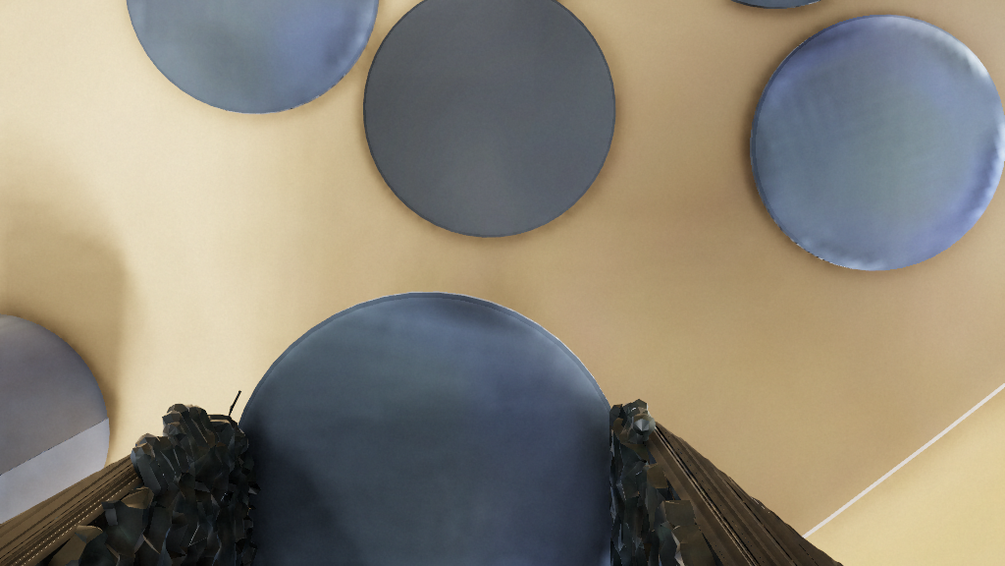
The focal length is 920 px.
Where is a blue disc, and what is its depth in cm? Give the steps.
Location: (848, 183)
Endpoints: (877, 14), (877, 270)
Size in the image = 270 - 14 = 256 px
Real size ~ 4.0 cm
Distance from the camera = focal length * real size / size in the image = 920 * 4.0 / 256 = 14.4 cm
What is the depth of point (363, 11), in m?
0.14
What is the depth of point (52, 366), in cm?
14.2
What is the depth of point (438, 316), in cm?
9.0
